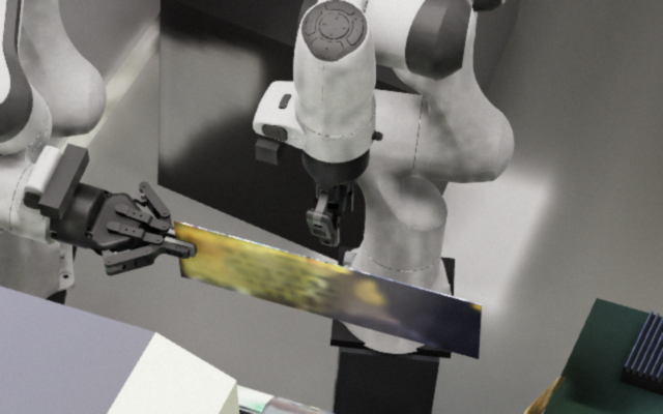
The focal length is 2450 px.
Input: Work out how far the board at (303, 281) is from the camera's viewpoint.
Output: 2.88 meters
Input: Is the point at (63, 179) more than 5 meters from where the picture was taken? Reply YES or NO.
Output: NO
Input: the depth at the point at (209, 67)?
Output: 4.17 meters
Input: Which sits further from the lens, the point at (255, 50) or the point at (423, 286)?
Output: the point at (255, 50)
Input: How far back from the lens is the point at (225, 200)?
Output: 4.32 meters
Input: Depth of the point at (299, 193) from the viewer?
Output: 4.22 meters
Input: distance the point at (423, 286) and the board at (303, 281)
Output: 0.53 meters
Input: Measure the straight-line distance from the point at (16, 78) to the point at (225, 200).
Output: 1.47 meters
